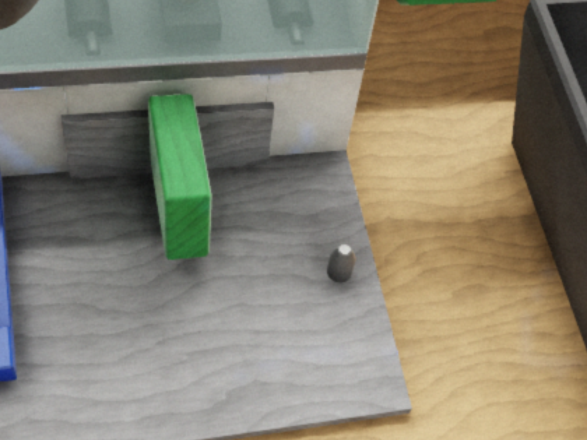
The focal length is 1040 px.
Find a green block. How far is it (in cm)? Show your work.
Position in the image: (215, 133)
Endpoints: (167, 95), (167, 259)
Size in the image = 259 - 95 = 164 px
Actual size ~ 4.7 cm
Distance from the camera = focal length * actual size / size in the image = 1040 * 4.7 / 164 = 29.8 cm
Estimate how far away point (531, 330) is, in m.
0.330
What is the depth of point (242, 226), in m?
0.325
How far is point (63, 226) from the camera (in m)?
0.314
